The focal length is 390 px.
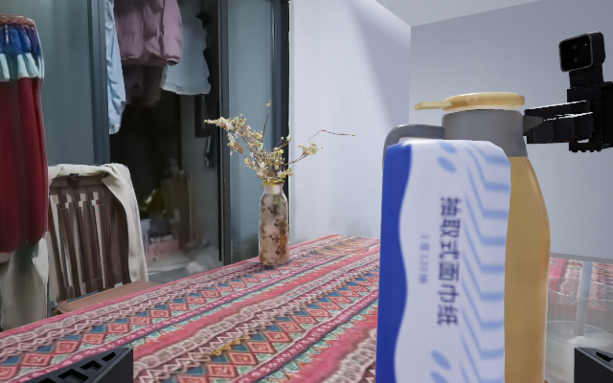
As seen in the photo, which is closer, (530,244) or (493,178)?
(493,178)

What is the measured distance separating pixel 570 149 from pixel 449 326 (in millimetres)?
522

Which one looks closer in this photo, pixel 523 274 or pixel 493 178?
pixel 493 178

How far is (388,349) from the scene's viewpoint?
0.244 metres

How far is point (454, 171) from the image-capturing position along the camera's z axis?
0.239 m

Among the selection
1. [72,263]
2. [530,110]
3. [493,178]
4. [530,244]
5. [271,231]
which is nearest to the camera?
[493,178]

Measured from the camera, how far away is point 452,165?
23.9cm

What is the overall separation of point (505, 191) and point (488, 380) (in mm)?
112

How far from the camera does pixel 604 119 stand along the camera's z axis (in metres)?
0.604

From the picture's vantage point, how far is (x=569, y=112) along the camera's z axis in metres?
0.549

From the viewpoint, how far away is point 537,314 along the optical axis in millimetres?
362

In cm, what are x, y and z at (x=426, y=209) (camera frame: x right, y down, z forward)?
(7.4, 1.1, 24.1)

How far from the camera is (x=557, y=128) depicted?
0.486 metres

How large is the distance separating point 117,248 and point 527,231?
5.416ft

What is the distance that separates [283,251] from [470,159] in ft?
2.233

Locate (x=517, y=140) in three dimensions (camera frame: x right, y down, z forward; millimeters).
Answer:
(200, -48, 371)

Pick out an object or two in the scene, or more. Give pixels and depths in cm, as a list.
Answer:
- blue white tissue pack (426, 295): 23.9 cm
- floral vase (269, 226): 87.4 cm
- chair (62, 188): 144.9 cm
- yellow blossom branches (226, 123): 83.1 cm

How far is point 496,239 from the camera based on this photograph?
0.782 feet
